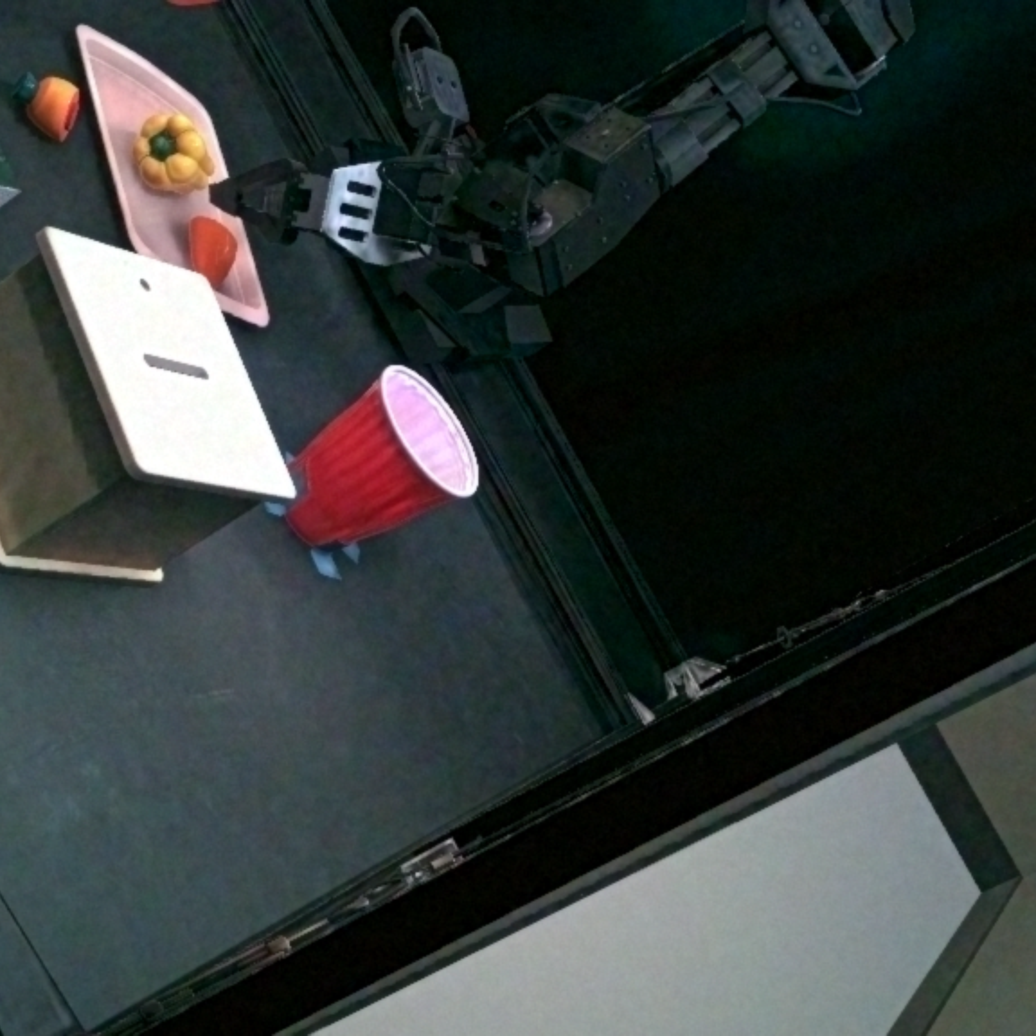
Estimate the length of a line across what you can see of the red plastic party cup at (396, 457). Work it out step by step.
True span: about 13.5 cm
Endpoints: (299, 535), (453, 412)
Span in the image = sqrt((453 - 299)^2 + (535 - 412)^2) = 197 px
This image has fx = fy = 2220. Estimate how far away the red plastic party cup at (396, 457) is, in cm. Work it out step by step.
Distance = focal length * true span / span in the image = 2220 * 13.5 / 197 = 152.1 cm
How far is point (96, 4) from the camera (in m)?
1.630
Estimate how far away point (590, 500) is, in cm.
190.9
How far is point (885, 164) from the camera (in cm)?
185.2
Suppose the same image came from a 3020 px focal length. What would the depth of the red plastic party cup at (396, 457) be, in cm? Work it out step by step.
Distance = focal length * true span / span in the image = 3020 * 13.5 / 197 = 207.0 cm
